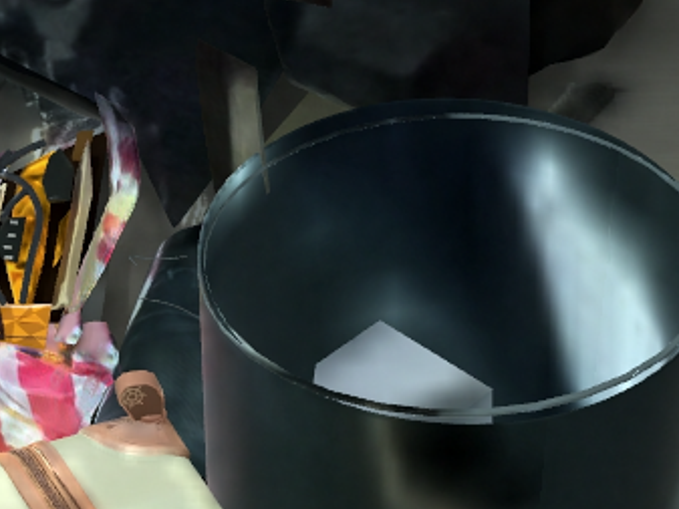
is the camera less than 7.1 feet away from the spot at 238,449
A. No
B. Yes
A. No

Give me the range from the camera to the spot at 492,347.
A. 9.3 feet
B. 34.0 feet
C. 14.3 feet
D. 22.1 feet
C. 14.3 feet

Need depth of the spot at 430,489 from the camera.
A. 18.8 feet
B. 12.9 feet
B. 12.9 feet

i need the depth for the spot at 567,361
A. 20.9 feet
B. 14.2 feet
B. 14.2 feet

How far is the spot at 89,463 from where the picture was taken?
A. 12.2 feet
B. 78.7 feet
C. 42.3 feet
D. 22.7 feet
A. 12.2 feet

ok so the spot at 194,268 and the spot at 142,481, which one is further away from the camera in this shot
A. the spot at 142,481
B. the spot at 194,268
B. the spot at 194,268

